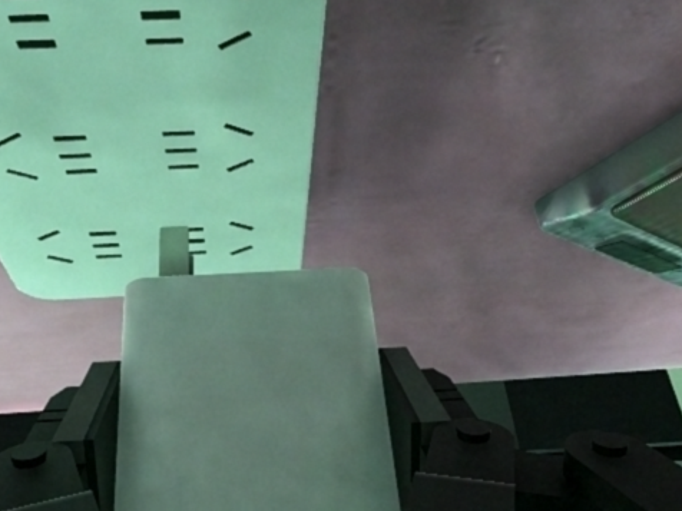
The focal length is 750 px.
Tell me the distance between the camera and the surface at x=198, y=145.
=> The depth is 7.2 inches.
Give the depth of the surface at x=172, y=96 relative to the camera.
=> That's 6.6 inches.
Between the white power adapter seen at x=305, y=461 and the surface at x=538, y=63, what's closest to the camera?
=> The white power adapter seen at x=305, y=461 is closer.
Of the surface at x=192, y=370 and the surface at x=674, y=16, which one is farther from the camera?
=> That would be the surface at x=674, y=16.
What's the depth of the surface at x=96, y=265 in this frame?
=> Somewhere near 8.9 inches.
Guess how far the surface at x=483, y=22 is from the lens.
=> Close to 7.8 inches.
